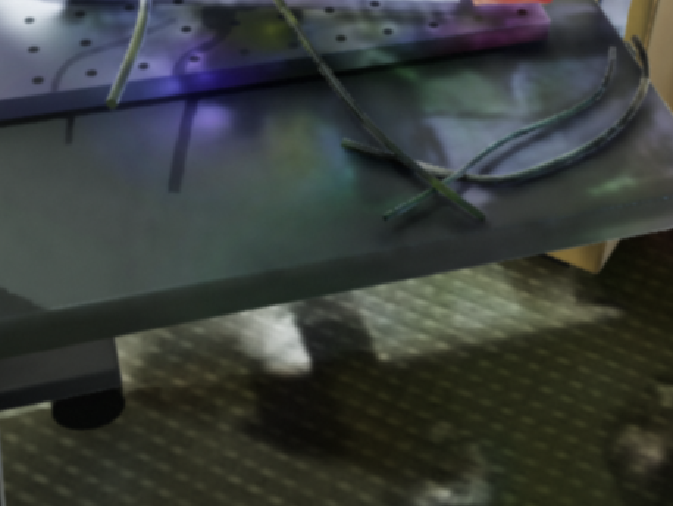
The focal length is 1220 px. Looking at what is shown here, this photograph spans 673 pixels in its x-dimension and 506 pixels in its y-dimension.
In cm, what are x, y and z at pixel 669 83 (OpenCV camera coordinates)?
(38.0, -19.4, 136.4)

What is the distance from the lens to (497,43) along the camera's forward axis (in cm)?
65.6

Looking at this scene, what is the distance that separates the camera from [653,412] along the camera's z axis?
1.37 m

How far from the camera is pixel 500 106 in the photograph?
0.62 m

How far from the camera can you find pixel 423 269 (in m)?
0.57

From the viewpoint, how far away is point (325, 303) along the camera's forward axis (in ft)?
4.92

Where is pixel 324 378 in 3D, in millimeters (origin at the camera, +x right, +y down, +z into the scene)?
(-13, 145, 1419)

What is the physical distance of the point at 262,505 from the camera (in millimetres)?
1304

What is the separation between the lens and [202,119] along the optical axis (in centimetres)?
61.7

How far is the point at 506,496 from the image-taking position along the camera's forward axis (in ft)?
4.27

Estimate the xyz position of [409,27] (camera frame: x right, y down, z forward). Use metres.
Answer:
(0.039, -0.120, 0.649)

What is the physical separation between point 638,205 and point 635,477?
2.652 feet

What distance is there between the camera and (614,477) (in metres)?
1.31

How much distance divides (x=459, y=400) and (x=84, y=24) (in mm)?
840

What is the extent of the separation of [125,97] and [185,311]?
132mm

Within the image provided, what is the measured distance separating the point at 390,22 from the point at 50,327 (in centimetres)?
24.3

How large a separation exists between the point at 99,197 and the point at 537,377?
0.92 metres
